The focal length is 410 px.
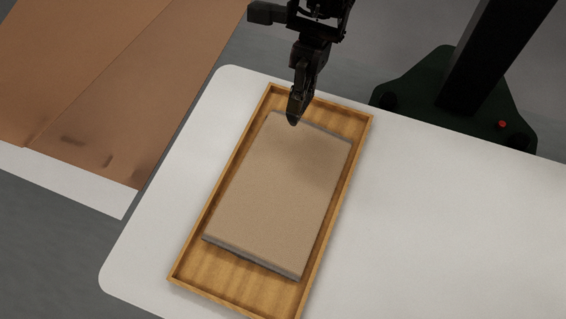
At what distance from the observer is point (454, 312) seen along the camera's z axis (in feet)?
2.492

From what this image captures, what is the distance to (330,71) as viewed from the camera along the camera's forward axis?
6.550ft

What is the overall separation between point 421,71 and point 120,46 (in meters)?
1.474

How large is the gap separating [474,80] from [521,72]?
83.6 cm

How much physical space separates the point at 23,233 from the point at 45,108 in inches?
23.90

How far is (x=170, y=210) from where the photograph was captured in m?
0.863

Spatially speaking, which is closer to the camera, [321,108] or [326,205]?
[326,205]

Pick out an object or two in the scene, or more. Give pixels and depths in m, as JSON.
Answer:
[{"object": "wooden tray", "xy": [350, 111], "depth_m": 0.940}, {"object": "brown towel", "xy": [267, 226], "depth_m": 0.808}]

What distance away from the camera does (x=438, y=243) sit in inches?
32.22

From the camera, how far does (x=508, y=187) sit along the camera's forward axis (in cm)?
87.0

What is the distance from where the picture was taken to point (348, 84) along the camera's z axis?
1.960 meters

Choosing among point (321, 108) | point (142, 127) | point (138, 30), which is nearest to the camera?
point (321, 108)

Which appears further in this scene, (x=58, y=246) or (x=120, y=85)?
(x=120, y=85)

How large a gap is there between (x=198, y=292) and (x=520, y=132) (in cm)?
123.8

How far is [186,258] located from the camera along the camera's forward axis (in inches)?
31.81

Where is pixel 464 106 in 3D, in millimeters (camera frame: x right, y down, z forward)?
(650, -192, 1464)

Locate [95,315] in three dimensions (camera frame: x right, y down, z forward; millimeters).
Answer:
(-700, 580, 1519)

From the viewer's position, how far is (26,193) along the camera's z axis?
1.741 metres
